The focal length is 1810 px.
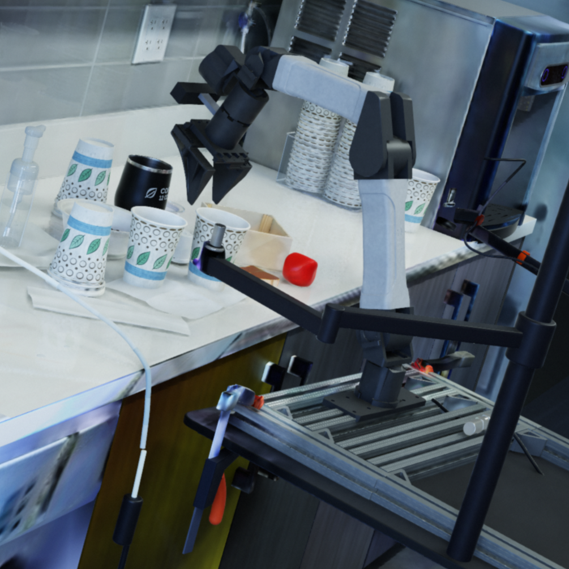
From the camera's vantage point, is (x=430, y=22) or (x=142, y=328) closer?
(x=142, y=328)

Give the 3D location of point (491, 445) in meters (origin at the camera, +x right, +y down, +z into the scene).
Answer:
(0.264, 0.206, 2.310)

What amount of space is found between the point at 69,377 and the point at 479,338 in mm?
527

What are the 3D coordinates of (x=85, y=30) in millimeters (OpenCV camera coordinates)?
(-356, -454, 3221)

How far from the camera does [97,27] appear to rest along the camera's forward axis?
10.682 ft

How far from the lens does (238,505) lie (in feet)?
9.923

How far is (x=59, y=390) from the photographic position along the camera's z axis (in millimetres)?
2271

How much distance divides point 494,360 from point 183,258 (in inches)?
57.51

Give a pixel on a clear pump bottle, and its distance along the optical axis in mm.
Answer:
(11,196), 2764 mm

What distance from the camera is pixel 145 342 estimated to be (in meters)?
2.541

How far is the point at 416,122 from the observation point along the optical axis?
370.4cm

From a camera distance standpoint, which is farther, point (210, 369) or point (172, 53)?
point (172, 53)

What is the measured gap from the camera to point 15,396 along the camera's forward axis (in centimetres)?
220.9

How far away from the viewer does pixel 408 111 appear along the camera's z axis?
8.937ft

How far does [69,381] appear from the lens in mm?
2311

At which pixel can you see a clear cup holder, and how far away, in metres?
(328, 165), 3.678 metres

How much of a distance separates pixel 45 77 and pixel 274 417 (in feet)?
2.944

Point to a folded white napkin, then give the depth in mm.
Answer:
(116,313), 2596 mm

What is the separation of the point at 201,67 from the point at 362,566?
56.13 inches

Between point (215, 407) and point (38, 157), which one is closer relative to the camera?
point (215, 407)
